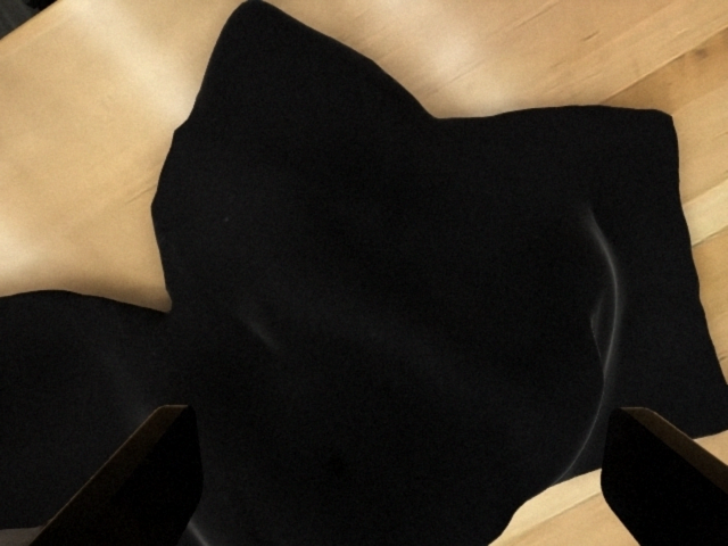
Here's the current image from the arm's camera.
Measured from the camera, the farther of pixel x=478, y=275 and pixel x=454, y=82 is pixel x=454, y=82.
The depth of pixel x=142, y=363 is 19.3 cm.
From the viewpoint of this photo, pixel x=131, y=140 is 20.5 cm away.
